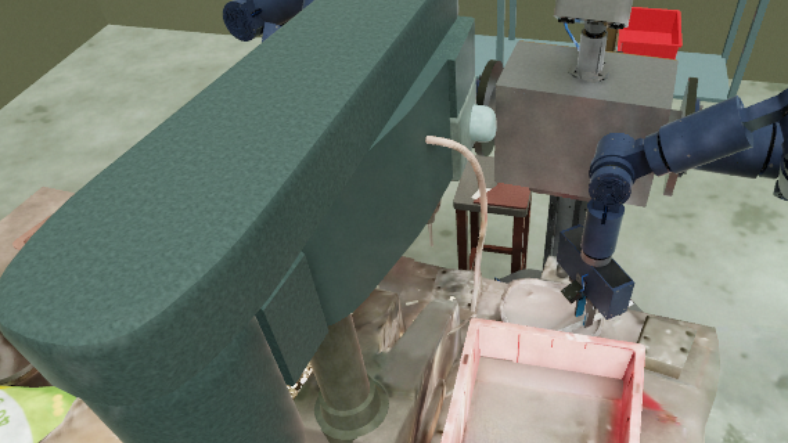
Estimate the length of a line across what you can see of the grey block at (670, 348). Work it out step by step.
True size: about 9.4 cm
Endpoints: (638, 338), (688, 355)
Size in pixels = sqrt((688 - 638)^2 + (355 - 338)^2) = 53 px
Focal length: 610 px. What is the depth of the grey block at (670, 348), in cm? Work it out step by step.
Distance from the camera = focal length * true size / size in pixels = 610 * 9.4 / 53 = 108.2 cm
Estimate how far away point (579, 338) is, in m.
1.05
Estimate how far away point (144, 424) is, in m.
0.46
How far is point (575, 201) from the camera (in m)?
1.47
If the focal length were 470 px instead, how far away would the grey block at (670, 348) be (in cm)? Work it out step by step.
Distance from the camera = focal length * true size / size in pixels = 470 * 9.4 / 53 = 83.4 cm
